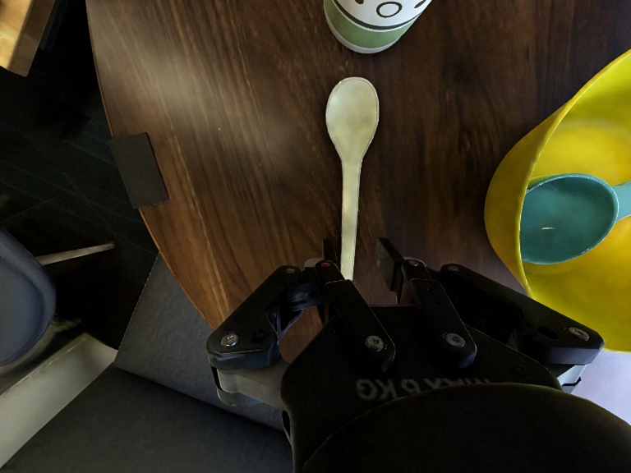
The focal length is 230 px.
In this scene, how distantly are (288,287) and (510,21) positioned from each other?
23.2 centimetres

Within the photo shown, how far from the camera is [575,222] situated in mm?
168

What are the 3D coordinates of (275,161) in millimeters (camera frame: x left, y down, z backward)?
(30, -56, -174)

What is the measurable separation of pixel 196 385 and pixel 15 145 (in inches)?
55.44

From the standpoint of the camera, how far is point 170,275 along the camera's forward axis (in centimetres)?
89.5

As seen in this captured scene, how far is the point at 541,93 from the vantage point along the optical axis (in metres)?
0.171

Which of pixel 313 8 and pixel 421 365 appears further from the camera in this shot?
pixel 313 8

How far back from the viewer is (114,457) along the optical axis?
0.747m

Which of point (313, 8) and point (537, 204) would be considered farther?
point (537, 204)

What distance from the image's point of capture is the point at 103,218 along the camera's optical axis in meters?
1.185

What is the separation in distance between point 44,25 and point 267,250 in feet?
1.688

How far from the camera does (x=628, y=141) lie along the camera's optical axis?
0.172 meters

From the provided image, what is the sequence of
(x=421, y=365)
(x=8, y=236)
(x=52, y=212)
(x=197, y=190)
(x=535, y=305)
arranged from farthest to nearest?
(x=52, y=212) → (x=8, y=236) → (x=197, y=190) → (x=535, y=305) → (x=421, y=365)

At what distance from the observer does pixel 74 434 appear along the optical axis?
75.1 centimetres

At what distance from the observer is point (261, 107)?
0.546 feet

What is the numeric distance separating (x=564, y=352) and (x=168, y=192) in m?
0.229

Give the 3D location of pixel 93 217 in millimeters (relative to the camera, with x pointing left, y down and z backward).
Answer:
(1126, -98, -1182)
